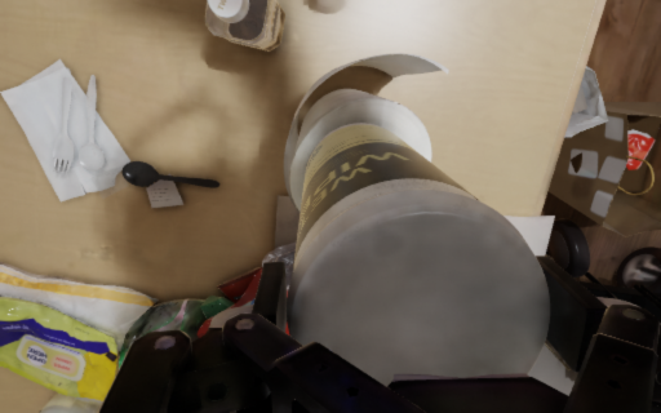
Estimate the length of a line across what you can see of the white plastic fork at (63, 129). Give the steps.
True span ~ 12.8 cm
Opposite edges: (63, 77), (63, 171)
Span in the image = 171 - 77 = 94 px
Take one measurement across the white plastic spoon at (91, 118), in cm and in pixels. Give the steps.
True span ~ 13.0 cm
Opposite edges: (91, 76), (91, 171)
Span in the image = 171 - 76 = 95 px
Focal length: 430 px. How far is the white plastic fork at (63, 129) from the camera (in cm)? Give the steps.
Distance = focal length * true span / span in the image = 430 * 12.8 / 94 = 58.6 cm
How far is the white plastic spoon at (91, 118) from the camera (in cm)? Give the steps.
Distance = focal length * true span / span in the image = 430 * 13.0 / 95 = 58.8 cm
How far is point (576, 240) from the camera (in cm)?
130.4
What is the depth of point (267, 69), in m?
0.577
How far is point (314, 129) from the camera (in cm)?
32.6
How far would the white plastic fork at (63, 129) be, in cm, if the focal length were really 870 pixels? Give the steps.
Distance = focal length * true span / span in the image = 870 * 12.8 / 94 = 118.5 cm
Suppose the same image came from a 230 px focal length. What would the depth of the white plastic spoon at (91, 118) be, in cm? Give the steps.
Distance = focal length * true span / span in the image = 230 * 13.0 / 95 = 31.5 cm
